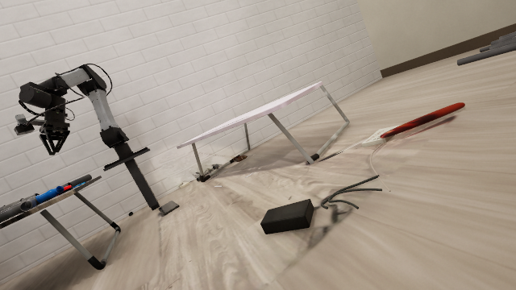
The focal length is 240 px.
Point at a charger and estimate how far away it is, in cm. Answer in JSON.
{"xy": [289, 220], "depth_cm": 49.1}
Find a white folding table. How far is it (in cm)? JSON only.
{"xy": [218, 130], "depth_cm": 92.4}
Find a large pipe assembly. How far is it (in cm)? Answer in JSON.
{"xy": [51, 192], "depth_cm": 74.3}
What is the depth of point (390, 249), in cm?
34.9
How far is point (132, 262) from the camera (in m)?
0.701
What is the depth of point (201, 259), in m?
0.549
